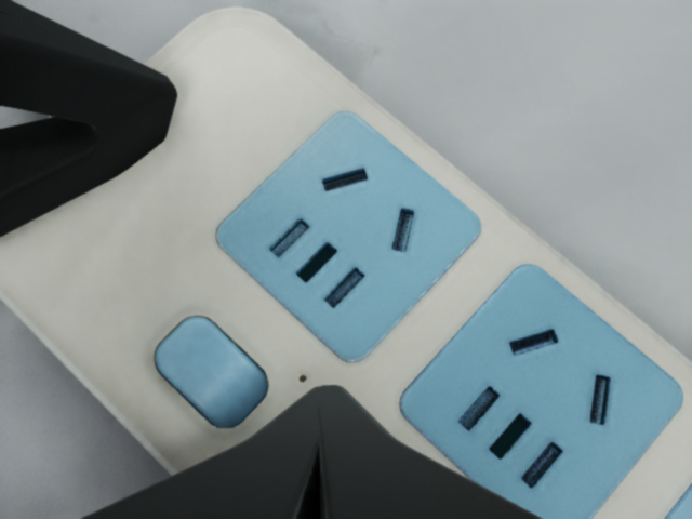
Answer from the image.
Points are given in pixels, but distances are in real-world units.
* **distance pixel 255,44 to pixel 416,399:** 7.0cm
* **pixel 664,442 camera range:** 12.6cm
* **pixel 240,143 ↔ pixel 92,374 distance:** 4.6cm
